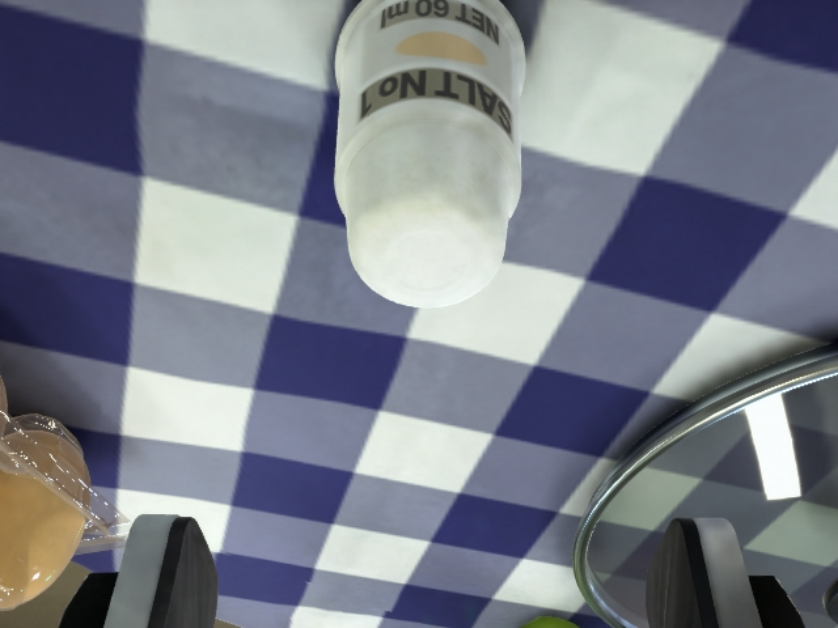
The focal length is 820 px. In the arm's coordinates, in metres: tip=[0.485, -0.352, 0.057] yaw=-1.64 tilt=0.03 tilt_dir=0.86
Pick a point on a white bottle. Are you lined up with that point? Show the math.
White bottle: at (401, 123)
Where the gripper would land: (432, 272)
Gap right in the image: about -0.005 m
Gap up in the image: about 0.019 m
Image right, in the arm's axes = (cos(yaw), sin(yaw)) = (cos(-1.64), sin(-1.64)) = (-0.069, -0.998)
Image up, in the arm's axes = (-sin(yaw), cos(yaw)) = (0.998, -0.069)
Move = gap right * image right + gap up * image up = -0.005 * (-0.069, -0.998) + 0.019 * (0.998, -0.069) = (0.019, 0.004) m
Target = tip + move = (0.485, -0.352) + (0.019, 0.004) = (0.504, -0.348) m
Distance to move = sqrt(0.019^2 + 0.004^2) = 0.019 m
Lined up (within 0.02 m)? 0.019 < 0.02, so yes
